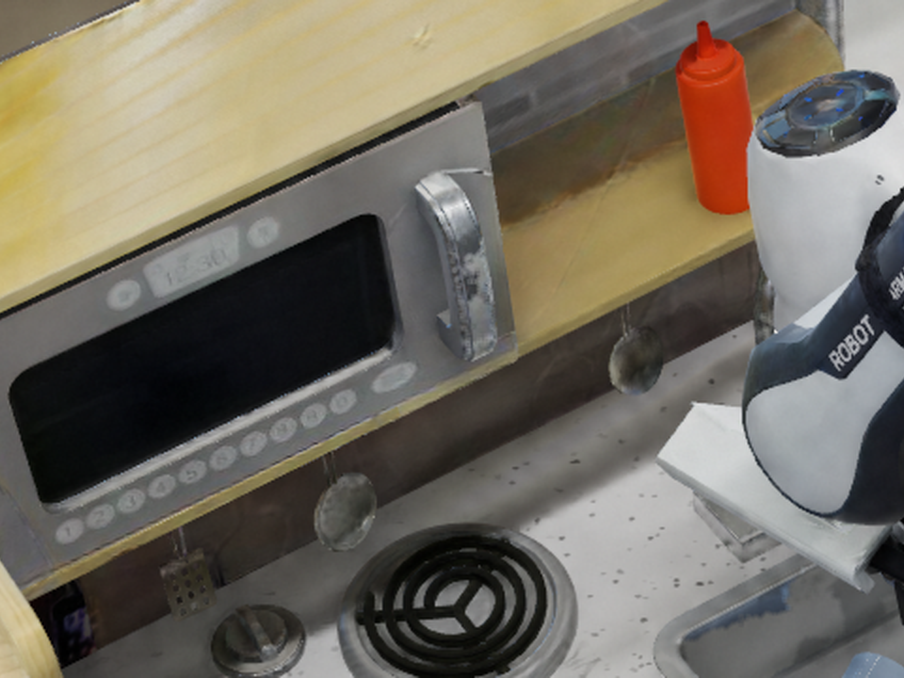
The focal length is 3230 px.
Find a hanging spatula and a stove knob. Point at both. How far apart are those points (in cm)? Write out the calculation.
Hanging spatula: at (189, 556), depth: about 174.0 cm
Stove knob: at (253, 626), depth: about 180.7 cm
Gap in the image plane: about 5.3 cm
Depth gap = 180.7 - 174.0 = 6.7 cm
Straight-line distance = sqrt(gap in the image plane^2 + depth gap^2) = sqrt(5.3^2 + 6.7^2) = 8.5 cm
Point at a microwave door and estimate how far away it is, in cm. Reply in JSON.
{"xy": [347, 294], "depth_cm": 155.1}
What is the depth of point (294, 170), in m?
1.475
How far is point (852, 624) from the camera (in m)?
1.859
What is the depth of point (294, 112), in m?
1.496
